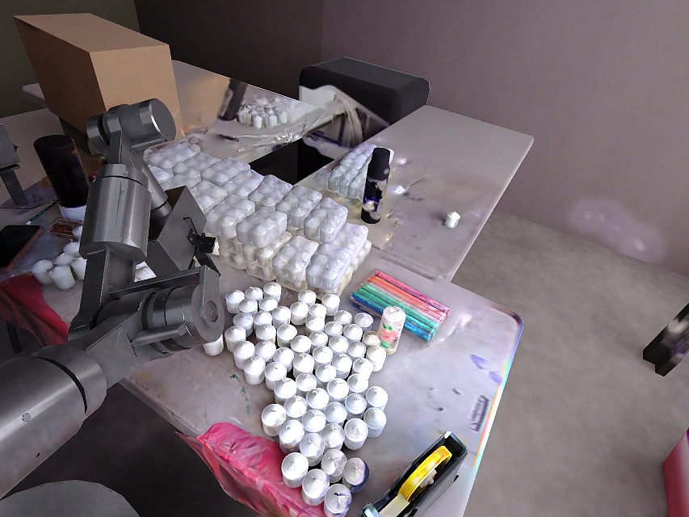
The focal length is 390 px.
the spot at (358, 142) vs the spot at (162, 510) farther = the spot at (358, 142)
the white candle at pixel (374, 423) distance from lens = 63 cm
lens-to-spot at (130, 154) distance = 54 cm
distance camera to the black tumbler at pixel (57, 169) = 90 cm
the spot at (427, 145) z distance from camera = 162 cm
